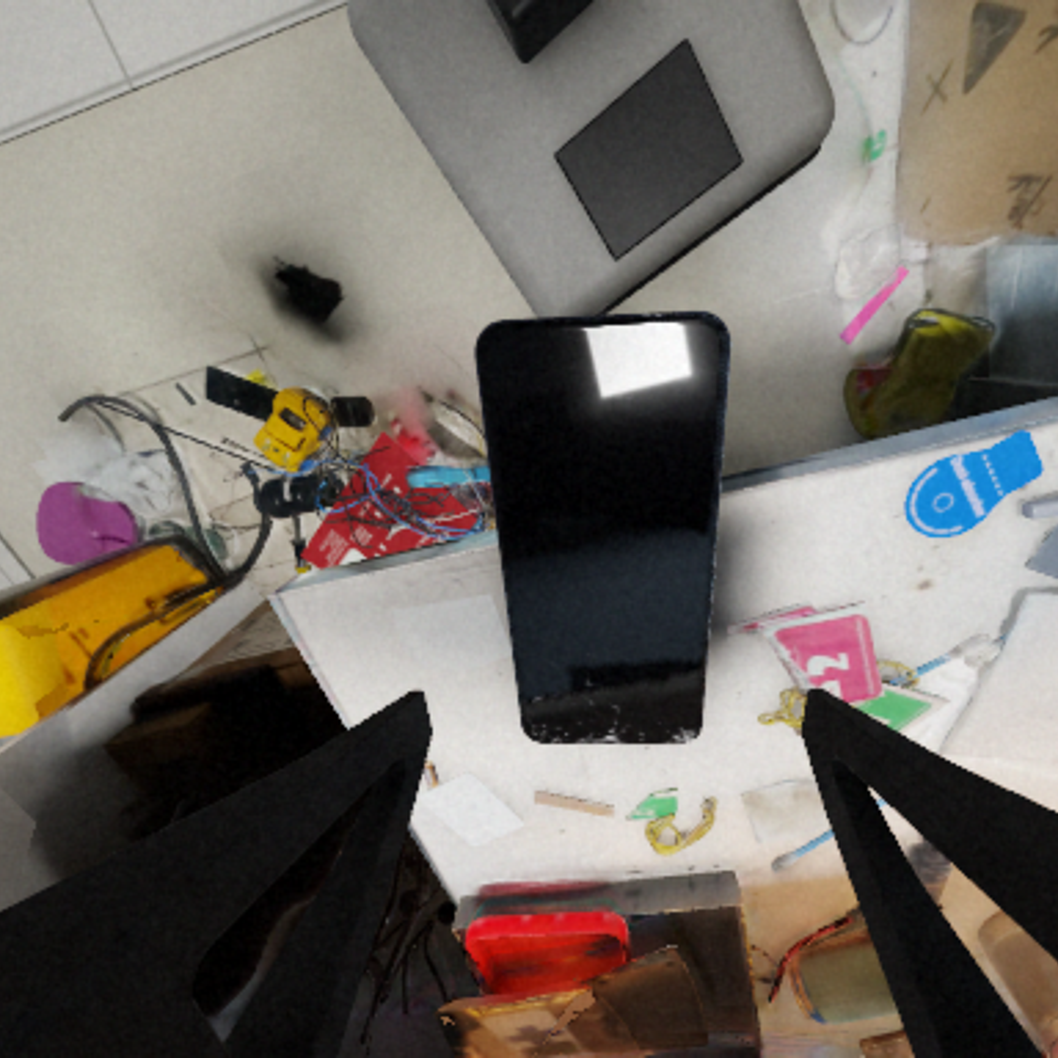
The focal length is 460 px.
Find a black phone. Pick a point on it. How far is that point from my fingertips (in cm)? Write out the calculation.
Where the fingertips would meet: pixel (612, 711), depth ≈ 11.0 cm
Black phone: pixel (626, 483), depth ≈ 15.0 cm
Ahead = object depth - fingertip depth = 15.0 - 11.0 = 4.0 cm
Right of the fingertips ≈ 0.7 cm
Down from the fingertips ≈ -5.8 cm
Straight-line distance = sqrt(ahead^2 + right^2 + down^2) = sqrt(4.0^2 + 0.7^2 + (-5.8)^2) = 7.1 cm
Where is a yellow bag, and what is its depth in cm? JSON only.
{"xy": [907, 376], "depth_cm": 81.7}
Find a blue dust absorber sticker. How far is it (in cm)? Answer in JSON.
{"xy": [954, 497], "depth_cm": 15.5}
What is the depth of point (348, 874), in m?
0.086
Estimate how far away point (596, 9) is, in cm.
55.0
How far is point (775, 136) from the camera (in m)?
0.590
